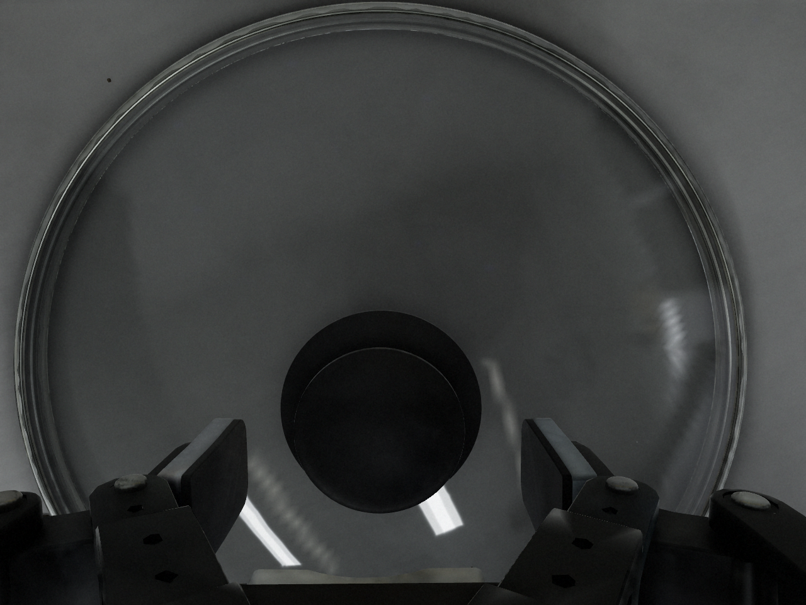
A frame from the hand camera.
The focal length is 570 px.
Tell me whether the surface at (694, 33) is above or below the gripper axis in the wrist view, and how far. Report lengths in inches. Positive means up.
4.8

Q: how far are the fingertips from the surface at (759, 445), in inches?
5.9

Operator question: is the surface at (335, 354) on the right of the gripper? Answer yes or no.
No.

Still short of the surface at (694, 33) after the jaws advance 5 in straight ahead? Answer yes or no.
No.

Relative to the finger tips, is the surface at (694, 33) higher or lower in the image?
Higher.

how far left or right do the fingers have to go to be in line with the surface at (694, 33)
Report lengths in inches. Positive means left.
-4.0

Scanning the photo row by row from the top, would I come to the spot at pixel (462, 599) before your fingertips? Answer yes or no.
No.

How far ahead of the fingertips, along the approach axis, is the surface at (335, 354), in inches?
0.7

